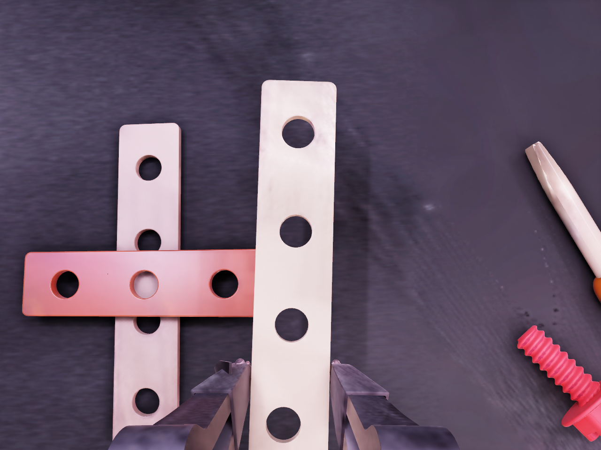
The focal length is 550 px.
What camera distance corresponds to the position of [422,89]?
269mm

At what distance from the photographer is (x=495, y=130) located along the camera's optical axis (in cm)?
26.7

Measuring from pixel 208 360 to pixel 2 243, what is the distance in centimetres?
11.4

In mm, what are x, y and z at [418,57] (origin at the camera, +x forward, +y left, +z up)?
(271, -58, 82)

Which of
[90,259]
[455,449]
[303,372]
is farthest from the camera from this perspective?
[90,259]

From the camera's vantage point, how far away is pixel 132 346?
0.828 feet

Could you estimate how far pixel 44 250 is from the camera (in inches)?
10.38

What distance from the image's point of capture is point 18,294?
10.30 inches

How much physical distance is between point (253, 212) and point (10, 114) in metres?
0.129

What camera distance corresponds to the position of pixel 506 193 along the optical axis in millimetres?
264

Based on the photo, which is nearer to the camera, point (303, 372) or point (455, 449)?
point (455, 449)

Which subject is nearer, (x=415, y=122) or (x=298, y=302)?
(x=298, y=302)

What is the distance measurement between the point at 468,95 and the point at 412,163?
0.142 feet

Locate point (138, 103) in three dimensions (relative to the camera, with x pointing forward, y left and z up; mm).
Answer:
(270, 79, 59)

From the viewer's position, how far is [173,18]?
0.901 ft

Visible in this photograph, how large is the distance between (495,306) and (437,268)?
3.1 cm

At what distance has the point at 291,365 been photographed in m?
0.200
